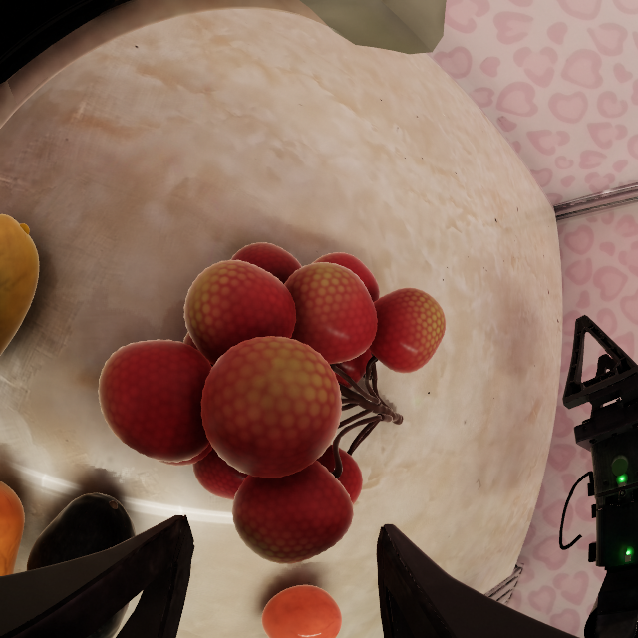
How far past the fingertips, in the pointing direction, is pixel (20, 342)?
2.8 centimeters.

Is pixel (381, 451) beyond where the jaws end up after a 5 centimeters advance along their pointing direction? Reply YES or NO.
YES.

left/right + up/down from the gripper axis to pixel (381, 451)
Right: 5.4 centimeters and down: 4.0 centimeters.

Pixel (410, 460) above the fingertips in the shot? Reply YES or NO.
YES.

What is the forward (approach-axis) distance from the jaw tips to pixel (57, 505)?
1.6 centimeters.

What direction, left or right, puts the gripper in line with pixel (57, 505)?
Left.

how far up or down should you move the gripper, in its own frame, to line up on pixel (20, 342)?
Up: 5.3 centimeters.

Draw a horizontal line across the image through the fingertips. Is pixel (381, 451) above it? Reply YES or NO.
YES.

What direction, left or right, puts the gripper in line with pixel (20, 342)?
Left.

